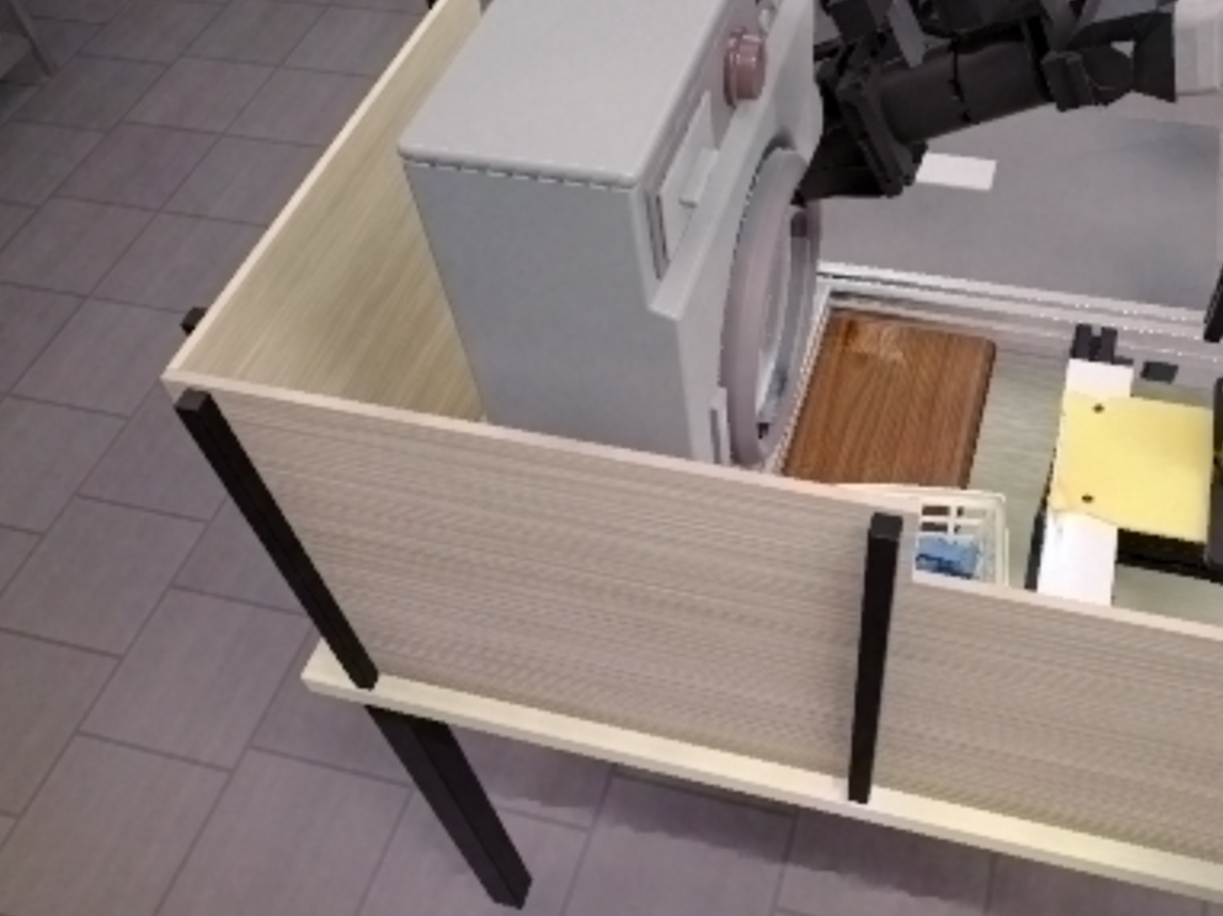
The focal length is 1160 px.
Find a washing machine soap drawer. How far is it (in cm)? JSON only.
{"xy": [673, 187], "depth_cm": 66.7}
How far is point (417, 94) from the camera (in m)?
1.078
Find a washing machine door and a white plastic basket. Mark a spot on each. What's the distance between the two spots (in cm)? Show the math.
Washing machine door: at (776, 305), depth ≈ 96.8 cm
White plastic basket: at (997, 507), depth ≈ 99.9 cm
Difference across the image ≈ 25.4 cm
Depth difference = 99.9 − 96.8 = 3.1 cm
Straight-line distance = √(difference across the image² + depth difference²) = √(25.4² + 3.1²) = 25.6 cm
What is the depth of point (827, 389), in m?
1.163
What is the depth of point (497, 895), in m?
1.718
